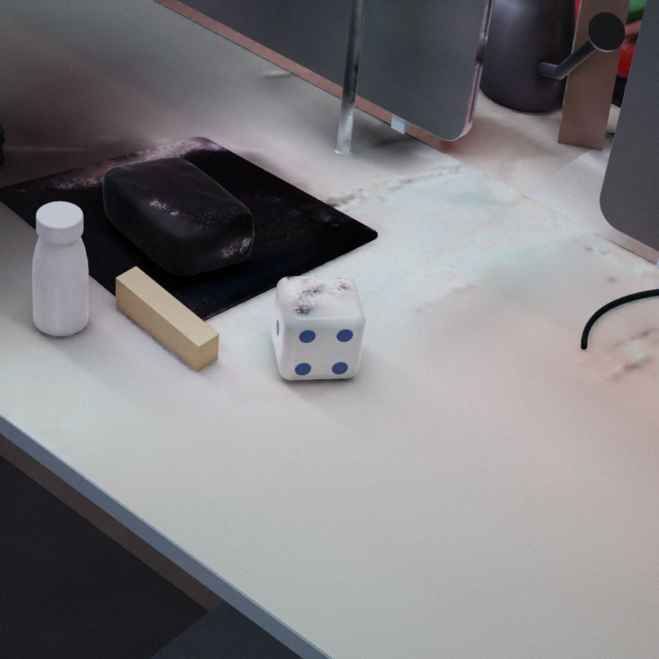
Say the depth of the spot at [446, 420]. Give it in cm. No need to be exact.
~172 cm
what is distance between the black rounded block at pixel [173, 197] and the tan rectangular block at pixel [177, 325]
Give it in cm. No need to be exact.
~18 cm
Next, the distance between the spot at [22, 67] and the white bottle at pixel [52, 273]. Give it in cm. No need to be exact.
~56 cm
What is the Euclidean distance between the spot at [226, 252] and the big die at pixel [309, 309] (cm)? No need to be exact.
~18 cm
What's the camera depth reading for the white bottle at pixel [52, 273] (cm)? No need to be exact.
~172 cm
